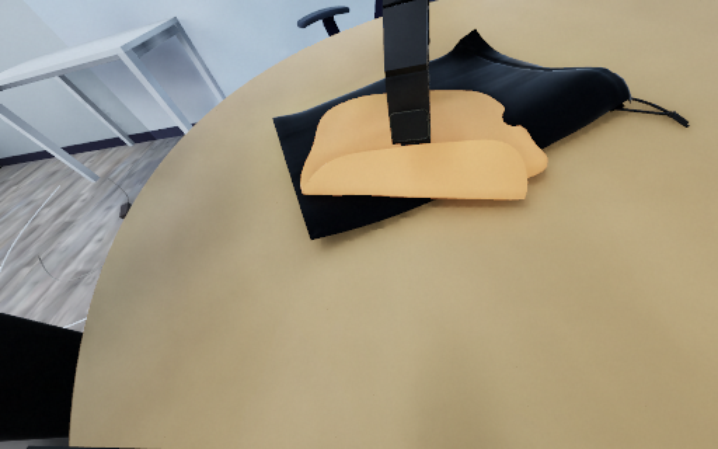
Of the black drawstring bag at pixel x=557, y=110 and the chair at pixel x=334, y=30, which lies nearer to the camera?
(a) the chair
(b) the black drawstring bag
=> b
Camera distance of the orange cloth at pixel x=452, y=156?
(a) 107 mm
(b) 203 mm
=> b
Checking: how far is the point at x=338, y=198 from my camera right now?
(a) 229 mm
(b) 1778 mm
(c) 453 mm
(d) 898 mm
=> a
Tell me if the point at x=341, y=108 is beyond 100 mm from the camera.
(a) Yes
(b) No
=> a
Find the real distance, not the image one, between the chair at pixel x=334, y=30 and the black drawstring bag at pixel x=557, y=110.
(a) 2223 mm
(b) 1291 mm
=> b
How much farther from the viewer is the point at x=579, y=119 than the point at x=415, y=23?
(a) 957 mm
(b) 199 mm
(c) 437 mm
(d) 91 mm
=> d
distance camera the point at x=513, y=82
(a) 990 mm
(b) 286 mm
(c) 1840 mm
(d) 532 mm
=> b
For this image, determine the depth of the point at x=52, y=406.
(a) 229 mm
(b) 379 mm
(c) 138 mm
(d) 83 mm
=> b
